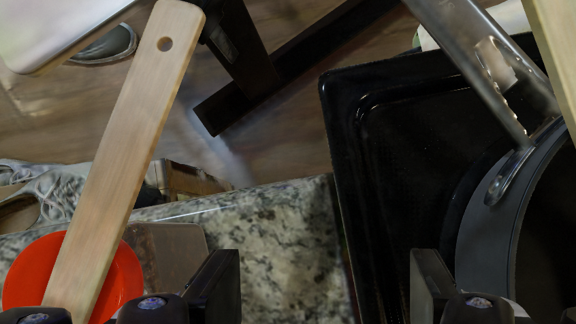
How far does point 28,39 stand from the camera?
0.50 meters

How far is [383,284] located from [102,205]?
167 millimetres

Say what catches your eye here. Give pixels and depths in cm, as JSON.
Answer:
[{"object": "slotted wooden spoon", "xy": [569, 19], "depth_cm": 16.9}, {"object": "wooden cooking utensil", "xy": [122, 189], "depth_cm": 24.8}]

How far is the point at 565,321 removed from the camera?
8.6cm

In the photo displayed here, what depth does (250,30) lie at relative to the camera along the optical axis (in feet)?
2.79

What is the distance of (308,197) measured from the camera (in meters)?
0.39

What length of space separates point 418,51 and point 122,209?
26.3 centimetres

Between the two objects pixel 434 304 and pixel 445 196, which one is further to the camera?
pixel 445 196

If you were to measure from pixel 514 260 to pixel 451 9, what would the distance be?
0.11 meters

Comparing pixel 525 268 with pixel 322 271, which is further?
pixel 322 271

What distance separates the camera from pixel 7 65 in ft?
1.62

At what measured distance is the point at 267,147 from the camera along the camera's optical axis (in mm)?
1270

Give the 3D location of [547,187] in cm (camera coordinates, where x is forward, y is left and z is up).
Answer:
(30.4, -15.5, -1.5)

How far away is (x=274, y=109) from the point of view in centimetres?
127.9

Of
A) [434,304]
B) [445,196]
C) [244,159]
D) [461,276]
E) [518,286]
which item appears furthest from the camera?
[244,159]

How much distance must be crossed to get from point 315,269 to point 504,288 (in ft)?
0.65

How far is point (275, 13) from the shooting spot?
1.31m

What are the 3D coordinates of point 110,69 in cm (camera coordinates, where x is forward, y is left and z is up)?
(133.8, 42.8, 22.7)
